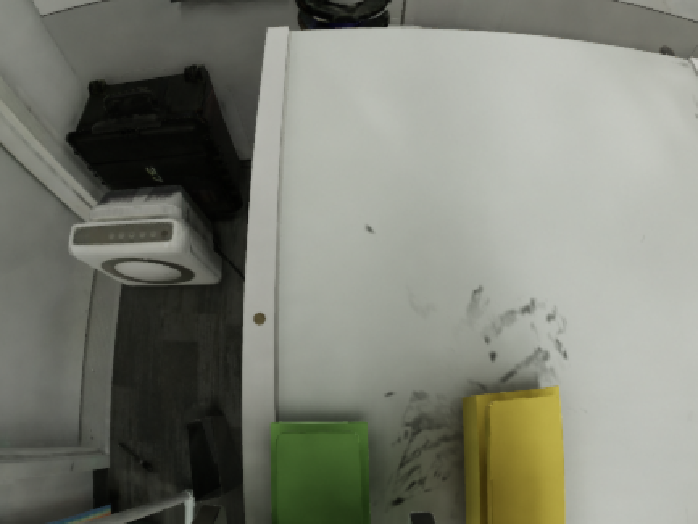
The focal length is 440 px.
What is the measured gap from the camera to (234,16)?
3.512 ft

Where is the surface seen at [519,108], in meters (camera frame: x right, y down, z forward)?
(0.089, -0.078, 0.205)

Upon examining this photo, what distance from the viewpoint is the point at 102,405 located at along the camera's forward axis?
4.755ft

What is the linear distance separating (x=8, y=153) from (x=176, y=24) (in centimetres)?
66.7

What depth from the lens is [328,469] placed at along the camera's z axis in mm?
128

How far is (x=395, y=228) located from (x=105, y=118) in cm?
137.0

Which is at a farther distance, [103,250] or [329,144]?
[103,250]

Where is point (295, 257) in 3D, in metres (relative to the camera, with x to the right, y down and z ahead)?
(-0.022, -0.002, 0.178)

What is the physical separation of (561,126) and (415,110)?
7.9 centimetres

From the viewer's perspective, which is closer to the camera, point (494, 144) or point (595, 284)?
point (595, 284)

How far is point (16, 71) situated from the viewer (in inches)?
35.13

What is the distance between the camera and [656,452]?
14.6cm

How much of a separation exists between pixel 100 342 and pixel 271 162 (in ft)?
5.53

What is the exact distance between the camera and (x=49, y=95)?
1067mm

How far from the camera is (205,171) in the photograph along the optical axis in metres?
1.40

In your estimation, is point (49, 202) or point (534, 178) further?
point (49, 202)

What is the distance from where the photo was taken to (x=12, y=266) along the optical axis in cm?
108.9
